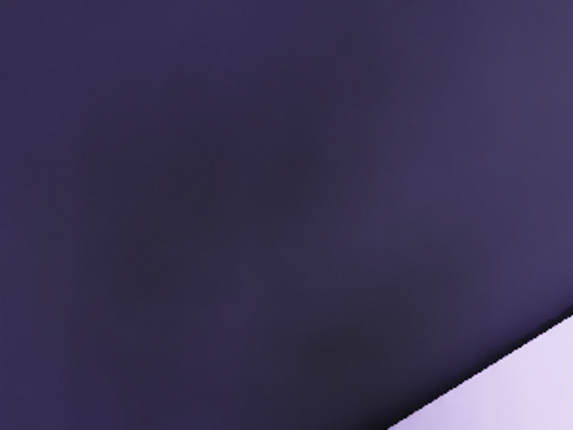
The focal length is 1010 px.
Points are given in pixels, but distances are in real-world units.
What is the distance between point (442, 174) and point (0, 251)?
107 mm

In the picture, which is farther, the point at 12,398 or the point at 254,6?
the point at 254,6

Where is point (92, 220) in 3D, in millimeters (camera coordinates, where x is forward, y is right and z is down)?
(243, -47, 1)

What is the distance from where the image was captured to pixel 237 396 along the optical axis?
0.23 meters

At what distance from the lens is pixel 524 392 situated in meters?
0.22

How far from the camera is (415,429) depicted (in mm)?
216

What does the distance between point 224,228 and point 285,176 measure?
0.77 inches

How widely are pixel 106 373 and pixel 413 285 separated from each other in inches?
2.90

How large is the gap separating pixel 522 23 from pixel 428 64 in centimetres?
2.6

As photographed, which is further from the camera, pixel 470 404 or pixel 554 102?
pixel 554 102

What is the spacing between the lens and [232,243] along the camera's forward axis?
0.788 feet

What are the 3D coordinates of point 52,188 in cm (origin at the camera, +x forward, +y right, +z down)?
(24.5, -5.7, -0.6)

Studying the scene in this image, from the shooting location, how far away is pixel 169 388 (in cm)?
22.9

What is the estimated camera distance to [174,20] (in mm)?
255

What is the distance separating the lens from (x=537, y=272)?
0.23 m

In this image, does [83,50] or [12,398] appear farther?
[83,50]

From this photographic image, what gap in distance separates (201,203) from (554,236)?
0.09 meters

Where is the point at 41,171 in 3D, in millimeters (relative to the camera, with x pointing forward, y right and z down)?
(247, -60, -11)

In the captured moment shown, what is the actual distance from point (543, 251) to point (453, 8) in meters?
0.07

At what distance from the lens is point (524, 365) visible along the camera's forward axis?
0.722 feet

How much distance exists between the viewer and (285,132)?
248mm
